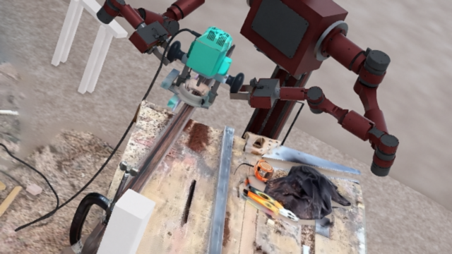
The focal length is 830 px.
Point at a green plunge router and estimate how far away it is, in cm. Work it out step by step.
Position in the image: (201, 61)
Opposite edges: (161, 82), (231, 59)
Apparent size = sqrt((231 - 161)^2 + (82 - 59)^2) = 74 px
Physical size: about 26.7 cm
Depth = focal length * physical size / apparent size = 830 * 26.7 / 74 = 299.5 cm
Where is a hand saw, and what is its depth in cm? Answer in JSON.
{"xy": [268, 149], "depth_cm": 302.7}
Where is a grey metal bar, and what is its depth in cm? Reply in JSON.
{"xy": [216, 242], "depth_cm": 250.0}
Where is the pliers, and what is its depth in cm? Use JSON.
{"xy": [260, 200], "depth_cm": 277.0}
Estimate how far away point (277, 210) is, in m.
2.760
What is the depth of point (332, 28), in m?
3.104
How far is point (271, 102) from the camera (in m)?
2.892
